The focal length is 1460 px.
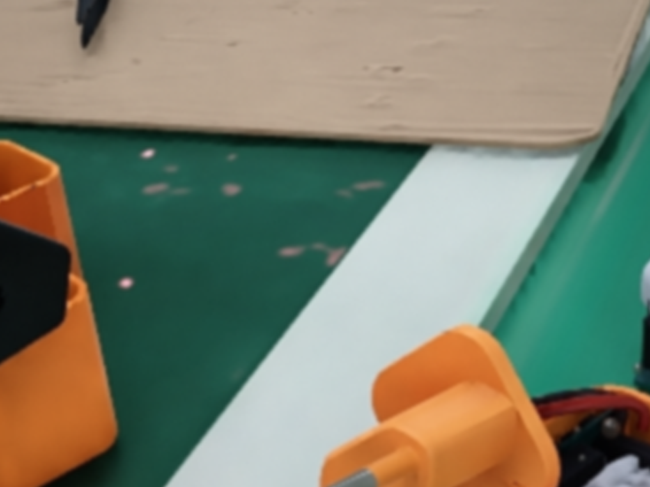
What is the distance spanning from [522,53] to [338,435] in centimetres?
19.0

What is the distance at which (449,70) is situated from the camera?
435 millimetres

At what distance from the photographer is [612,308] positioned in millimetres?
329

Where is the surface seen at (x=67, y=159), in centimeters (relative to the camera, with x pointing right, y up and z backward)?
(-7.3, 2.4, -41.8)

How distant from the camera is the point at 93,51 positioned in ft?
1.582

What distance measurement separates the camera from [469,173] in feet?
1.250

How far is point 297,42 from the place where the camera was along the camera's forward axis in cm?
46.9

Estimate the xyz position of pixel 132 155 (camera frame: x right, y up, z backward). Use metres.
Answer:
(-0.055, 0.025, -0.416)

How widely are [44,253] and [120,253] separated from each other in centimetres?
11.7

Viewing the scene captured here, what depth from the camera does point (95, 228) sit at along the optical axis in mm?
378

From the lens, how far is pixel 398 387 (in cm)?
23.3

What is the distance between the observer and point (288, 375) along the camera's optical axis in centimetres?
30.6

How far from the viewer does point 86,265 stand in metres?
0.361

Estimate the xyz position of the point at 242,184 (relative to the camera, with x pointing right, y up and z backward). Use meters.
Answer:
(-0.022, 0.016, -0.392)
